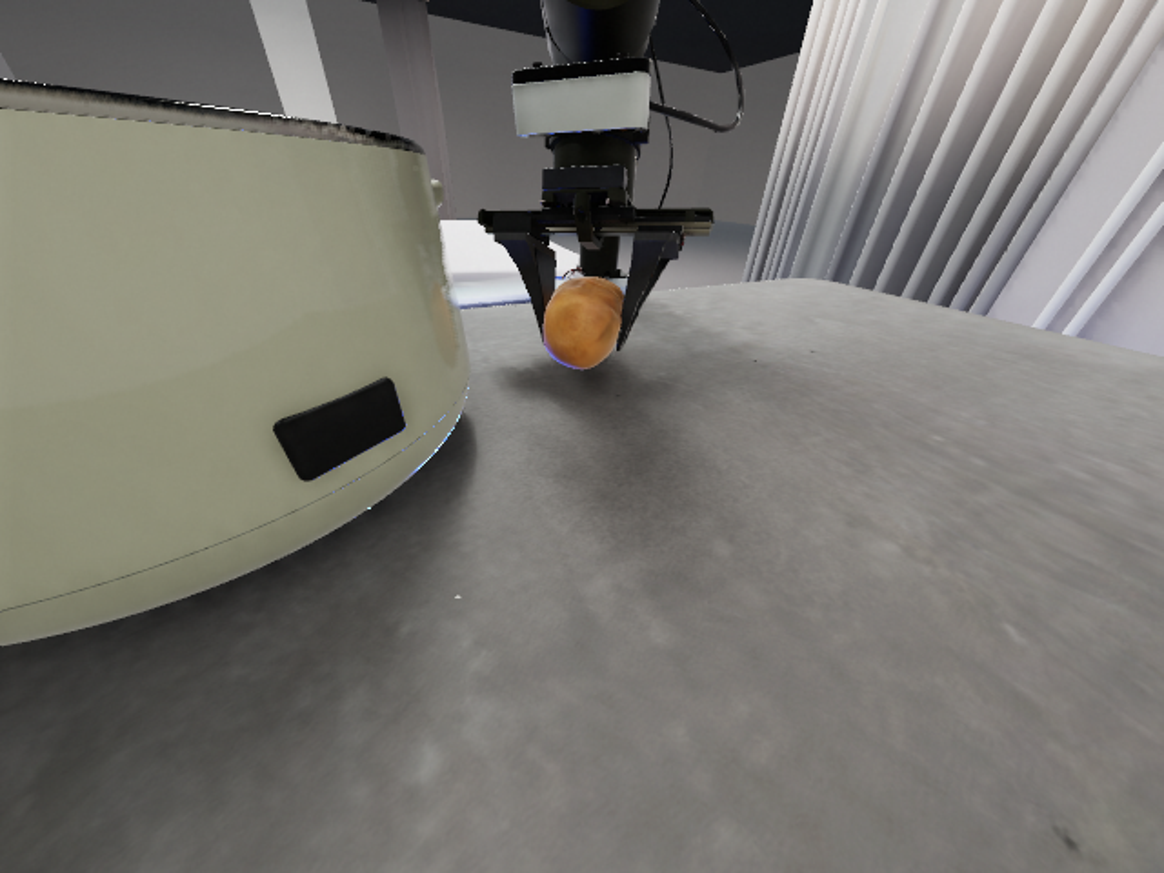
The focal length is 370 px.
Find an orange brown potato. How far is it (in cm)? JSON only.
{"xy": [581, 339], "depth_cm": 24.7}
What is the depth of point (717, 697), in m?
0.111
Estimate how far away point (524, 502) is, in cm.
17.5
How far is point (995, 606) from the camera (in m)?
0.139
